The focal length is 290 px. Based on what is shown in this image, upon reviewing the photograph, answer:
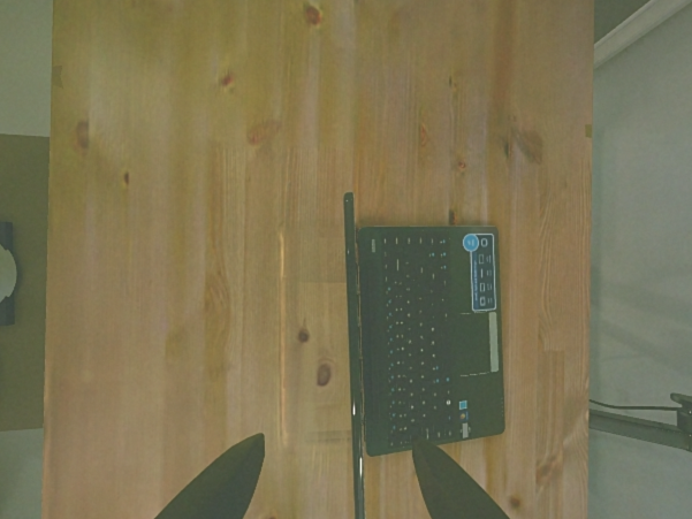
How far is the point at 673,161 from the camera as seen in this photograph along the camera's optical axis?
579mm

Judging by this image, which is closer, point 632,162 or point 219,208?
point 219,208

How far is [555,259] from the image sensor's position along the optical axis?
436 mm

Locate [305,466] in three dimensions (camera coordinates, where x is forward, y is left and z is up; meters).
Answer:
(0.386, 0.054, -0.278)

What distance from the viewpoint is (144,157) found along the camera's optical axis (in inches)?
14.70

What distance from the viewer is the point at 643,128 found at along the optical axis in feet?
2.084

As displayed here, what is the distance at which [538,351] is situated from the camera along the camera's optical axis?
429 millimetres

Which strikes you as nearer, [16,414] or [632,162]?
[16,414]

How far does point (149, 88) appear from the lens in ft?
1.235

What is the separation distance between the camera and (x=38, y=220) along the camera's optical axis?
50.4cm

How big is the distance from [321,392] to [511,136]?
1.495 feet

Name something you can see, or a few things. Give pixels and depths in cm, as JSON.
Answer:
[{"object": "black laptop", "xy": [411, 384], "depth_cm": 38.1}]

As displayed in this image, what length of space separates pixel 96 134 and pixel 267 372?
0.365 m

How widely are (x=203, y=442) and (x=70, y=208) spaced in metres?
0.333

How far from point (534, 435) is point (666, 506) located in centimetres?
44.2

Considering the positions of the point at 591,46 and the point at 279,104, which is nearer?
the point at 279,104

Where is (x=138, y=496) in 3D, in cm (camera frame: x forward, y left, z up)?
(36.1, 25.8, -29.6)

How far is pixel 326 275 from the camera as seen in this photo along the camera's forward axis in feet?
1.299
